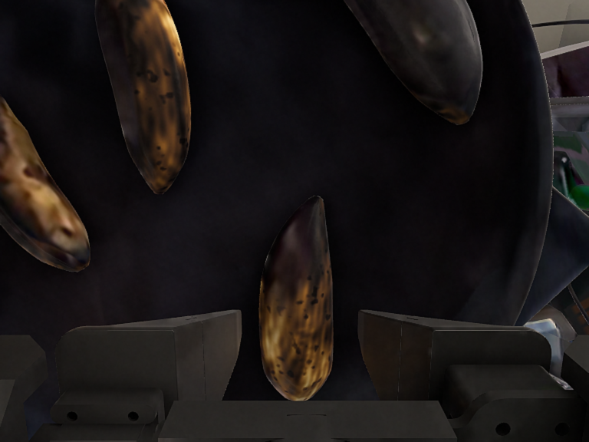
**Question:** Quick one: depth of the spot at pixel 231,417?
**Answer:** 7.8 cm

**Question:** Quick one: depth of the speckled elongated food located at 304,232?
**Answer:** 17.5 cm

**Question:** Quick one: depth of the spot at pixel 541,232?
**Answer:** 18.2 cm

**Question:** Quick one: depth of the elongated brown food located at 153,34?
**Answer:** 15.6 cm

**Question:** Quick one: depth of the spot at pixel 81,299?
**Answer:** 19.9 cm

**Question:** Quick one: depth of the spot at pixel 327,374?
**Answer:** 18.8 cm

